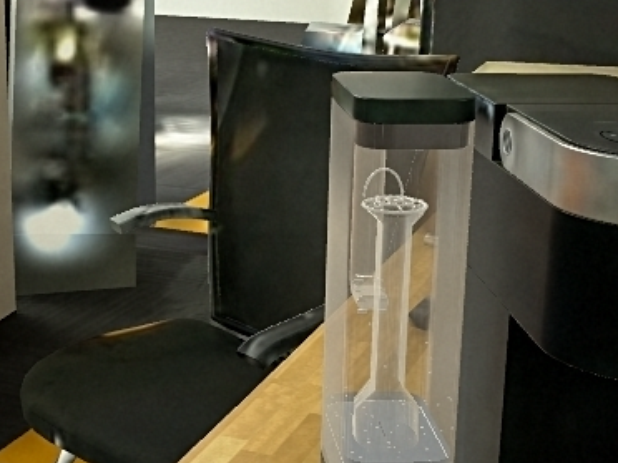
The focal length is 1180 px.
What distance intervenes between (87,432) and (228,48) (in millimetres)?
693

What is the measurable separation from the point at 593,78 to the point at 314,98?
3.368ft

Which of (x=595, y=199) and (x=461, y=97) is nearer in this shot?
(x=595, y=199)

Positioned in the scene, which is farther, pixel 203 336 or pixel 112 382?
pixel 203 336

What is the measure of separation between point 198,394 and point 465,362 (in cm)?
96.9

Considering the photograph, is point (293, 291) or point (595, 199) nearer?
point (595, 199)

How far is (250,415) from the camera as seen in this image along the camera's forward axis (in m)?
1.006

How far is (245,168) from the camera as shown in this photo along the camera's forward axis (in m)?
2.011

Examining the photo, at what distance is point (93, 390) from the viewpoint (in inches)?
66.76

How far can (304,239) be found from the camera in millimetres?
1838

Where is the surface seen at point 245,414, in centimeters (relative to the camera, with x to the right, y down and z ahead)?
(-5.5, 15.6, 100.9)

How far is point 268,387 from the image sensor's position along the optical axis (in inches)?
41.95

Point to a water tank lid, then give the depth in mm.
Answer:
(406,102), 708 mm

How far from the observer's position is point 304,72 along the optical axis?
182.1cm

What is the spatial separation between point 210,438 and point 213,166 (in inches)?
45.61

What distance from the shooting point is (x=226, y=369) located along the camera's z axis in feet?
5.871

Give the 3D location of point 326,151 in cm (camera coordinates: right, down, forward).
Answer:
(2.7, -12.2, 180.1)

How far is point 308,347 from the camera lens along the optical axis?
1164 millimetres
